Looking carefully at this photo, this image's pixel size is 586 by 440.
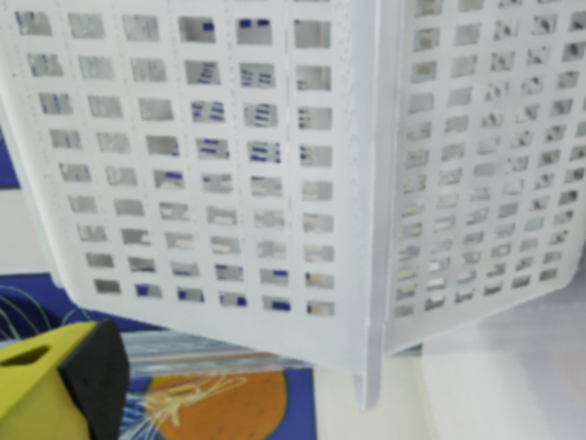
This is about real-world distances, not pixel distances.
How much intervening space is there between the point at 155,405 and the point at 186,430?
5.2cm

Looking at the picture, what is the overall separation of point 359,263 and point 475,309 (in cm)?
10.9

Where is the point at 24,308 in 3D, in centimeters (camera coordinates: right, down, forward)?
(-30.2, 9.7, 68.6)

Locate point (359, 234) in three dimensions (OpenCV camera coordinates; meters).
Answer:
(0.019, 0.004, 0.158)

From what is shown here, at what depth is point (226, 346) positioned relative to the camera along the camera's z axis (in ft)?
2.332

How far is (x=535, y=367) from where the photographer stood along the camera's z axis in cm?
32.8

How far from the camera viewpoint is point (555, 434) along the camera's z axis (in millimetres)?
307

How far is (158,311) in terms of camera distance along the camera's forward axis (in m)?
0.192

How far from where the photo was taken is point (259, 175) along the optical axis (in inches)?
6.04

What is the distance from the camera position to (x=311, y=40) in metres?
0.450

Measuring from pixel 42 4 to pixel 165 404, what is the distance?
60.3 centimetres

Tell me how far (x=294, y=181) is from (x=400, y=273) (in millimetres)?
533

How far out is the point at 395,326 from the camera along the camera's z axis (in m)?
0.242

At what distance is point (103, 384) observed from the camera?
9.0cm

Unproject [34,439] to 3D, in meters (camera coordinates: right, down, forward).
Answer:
(-0.031, 0.026, 0.073)

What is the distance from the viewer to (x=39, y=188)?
0.172m

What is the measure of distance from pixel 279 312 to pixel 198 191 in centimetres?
4.7
